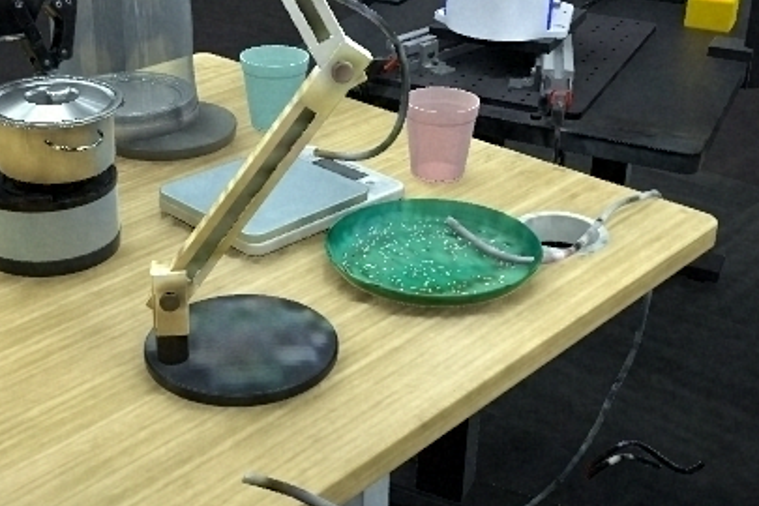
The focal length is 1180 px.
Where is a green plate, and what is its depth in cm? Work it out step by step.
Pixel: (413, 270)
Edge pixels: (326, 253), (543, 253)
Apparent span = 543 − 326 = 217 px
Physical span ≈ 19.1 cm
Depth = focal length × physical span / apparent span = 1180 × 19.1 / 217 = 103.9 cm
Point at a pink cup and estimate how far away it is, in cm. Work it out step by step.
Pixel: (450, 141)
Edge pixels: (443, 88), (443, 183)
Apparent span = 183 − 88 = 95 px
Physical span ≈ 10.3 cm
Depth = focal length × physical span / apparent span = 1180 × 10.3 / 95 = 127.9 cm
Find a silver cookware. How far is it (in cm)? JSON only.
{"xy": [47, 94], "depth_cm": 99.5}
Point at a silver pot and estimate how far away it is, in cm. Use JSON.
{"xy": [42, 150], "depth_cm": 97.4}
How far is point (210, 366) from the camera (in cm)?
86.3
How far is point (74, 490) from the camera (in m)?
0.752
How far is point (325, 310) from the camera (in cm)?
96.7
